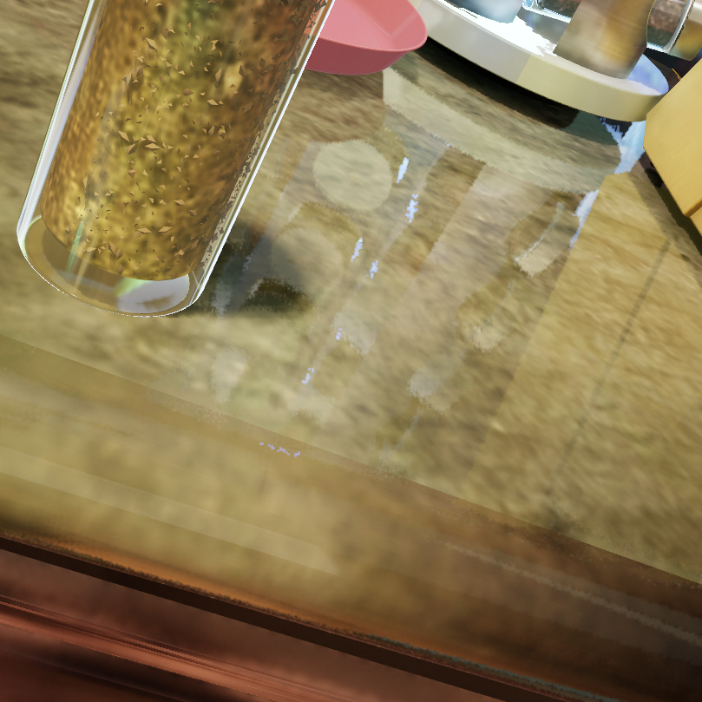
(1) In three-dimensional space, how far apart are pixel column 552, row 20 and pixel column 626, row 487?
Solution: 38.8 cm
(2) How far away from the viewer does pixel column 249, row 307 sit?
Solution: 22.8 cm
(3) Could you check if pixel column 626, row 487 is closer to the camera than 50 cm? Yes or no?
Solution: Yes
(4) Looking at this photo, is pixel column 271, row 243 or pixel column 167, row 534 farther from where the picture was taken?
Solution: Pixel column 271, row 243
